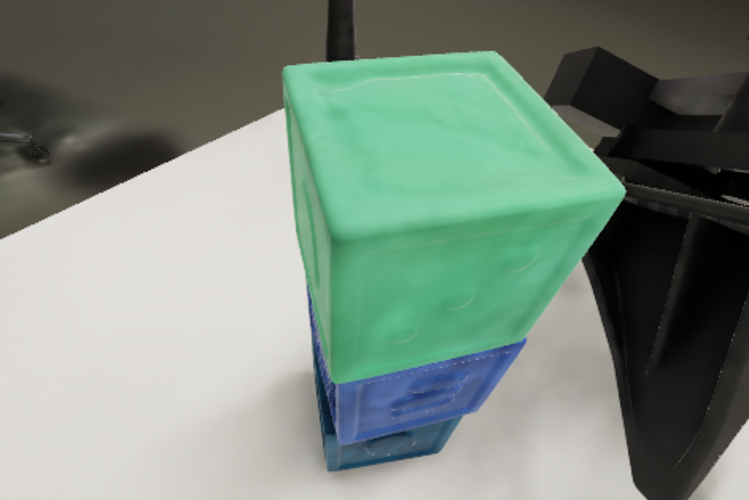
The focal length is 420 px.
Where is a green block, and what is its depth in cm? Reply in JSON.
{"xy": [414, 258], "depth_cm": 7.4}
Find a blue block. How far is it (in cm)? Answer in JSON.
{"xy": [406, 397], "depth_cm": 12.9}
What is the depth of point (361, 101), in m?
0.09
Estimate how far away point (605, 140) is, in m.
0.17
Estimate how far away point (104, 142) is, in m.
1.52
